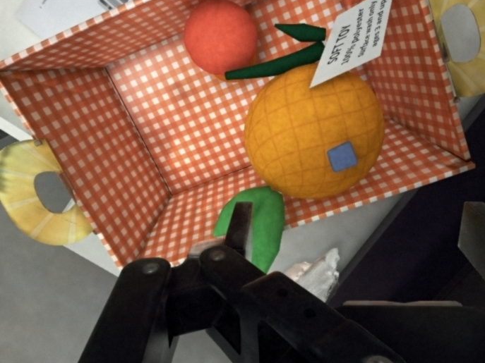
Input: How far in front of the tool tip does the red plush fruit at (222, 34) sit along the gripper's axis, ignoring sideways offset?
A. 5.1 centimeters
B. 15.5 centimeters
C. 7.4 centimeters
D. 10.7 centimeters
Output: D. 10.7 centimeters
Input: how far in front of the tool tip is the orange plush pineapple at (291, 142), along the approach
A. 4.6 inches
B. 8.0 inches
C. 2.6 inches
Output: C. 2.6 inches
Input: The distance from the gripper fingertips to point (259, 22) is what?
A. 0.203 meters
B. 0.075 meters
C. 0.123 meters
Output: A. 0.203 meters
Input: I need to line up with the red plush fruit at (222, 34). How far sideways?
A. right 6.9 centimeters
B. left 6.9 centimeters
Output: B. left 6.9 centimeters
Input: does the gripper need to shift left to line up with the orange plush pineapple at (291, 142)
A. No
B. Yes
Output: B. Yes
